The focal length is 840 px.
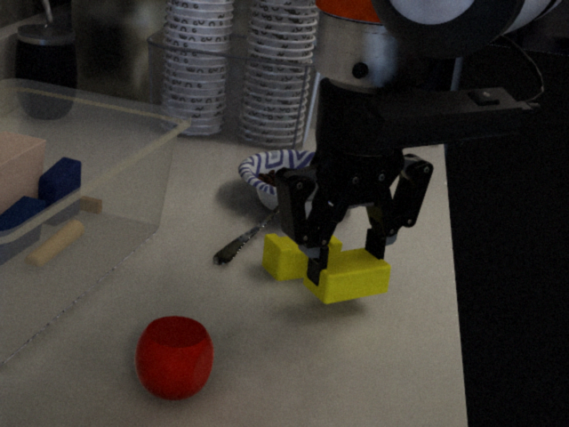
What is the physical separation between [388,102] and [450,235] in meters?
0.365

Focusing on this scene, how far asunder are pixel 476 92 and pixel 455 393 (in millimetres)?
225

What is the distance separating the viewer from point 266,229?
872 millimetres

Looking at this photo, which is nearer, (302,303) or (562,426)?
(302,303)

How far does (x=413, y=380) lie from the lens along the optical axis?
64.5cm

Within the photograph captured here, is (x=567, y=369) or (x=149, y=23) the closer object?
(x=149, y=23)

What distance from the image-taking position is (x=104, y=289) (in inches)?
28.36

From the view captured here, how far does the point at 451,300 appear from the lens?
77.4 cm

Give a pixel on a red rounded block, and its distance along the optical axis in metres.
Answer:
(181, 371), 0.572 metres

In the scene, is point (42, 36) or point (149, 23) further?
point (149, 23)

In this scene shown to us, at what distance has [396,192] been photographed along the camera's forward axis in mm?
739

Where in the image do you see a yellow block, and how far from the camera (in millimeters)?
(362, 274), 710 millimeters

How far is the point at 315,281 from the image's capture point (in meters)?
0.712

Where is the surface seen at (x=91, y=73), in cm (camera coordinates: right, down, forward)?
(-28.3, -20.5, 123.5)

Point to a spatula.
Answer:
(229, 251)

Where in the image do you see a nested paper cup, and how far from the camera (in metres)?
(260, 9), 1.058 metres

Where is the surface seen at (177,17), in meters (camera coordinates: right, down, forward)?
(-0.135, -0.248, 1.067)

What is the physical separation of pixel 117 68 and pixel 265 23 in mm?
276

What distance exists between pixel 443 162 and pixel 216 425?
666mm

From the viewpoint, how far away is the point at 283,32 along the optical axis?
3.456 feet

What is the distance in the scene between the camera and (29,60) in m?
1.074
